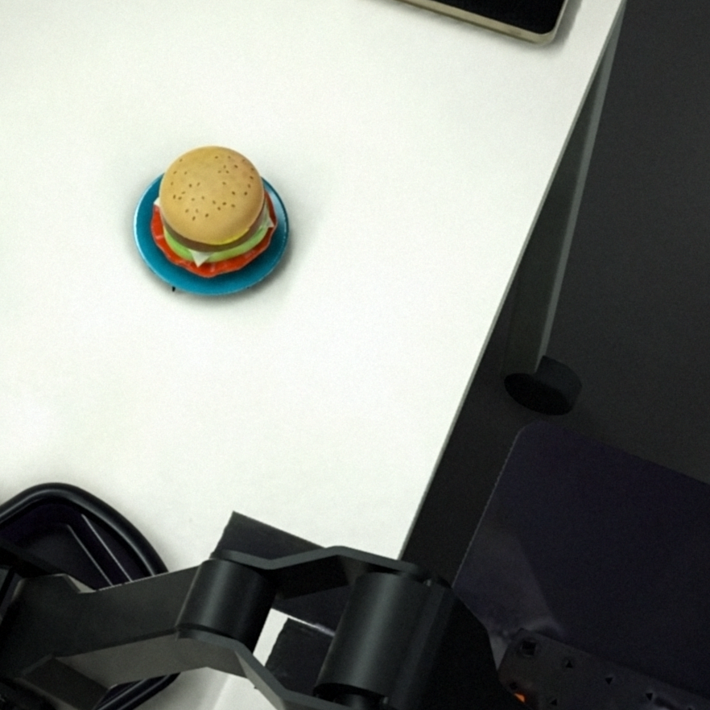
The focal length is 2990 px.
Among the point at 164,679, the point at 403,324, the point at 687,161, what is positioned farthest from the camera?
the point at 687,161

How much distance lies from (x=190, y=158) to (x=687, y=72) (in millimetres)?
1078

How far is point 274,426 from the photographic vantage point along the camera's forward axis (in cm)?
188.3

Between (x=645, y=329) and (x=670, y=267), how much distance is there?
6.9 cm

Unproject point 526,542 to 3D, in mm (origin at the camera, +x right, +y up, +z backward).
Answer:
(105, -114, -1824)

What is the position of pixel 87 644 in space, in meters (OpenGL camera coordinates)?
(-0.135, -0.146, -1.516)

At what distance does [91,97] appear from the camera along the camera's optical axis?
6.491ft

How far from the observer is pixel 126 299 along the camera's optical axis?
191.6cm

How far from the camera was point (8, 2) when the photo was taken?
2007 mm

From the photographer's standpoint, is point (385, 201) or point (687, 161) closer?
point (385, 201)

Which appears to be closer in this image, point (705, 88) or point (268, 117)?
point (268, 117)

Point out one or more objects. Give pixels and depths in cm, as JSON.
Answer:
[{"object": "toy hamburger", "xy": [211, 197], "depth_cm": 186.9}]

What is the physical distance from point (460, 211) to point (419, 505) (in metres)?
0.21

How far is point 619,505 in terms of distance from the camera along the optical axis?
183.6 cm

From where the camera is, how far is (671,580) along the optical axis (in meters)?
1.82

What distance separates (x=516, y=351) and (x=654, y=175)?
0.29m

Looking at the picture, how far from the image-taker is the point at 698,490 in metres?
1.84

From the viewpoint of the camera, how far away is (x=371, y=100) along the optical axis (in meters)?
1.99
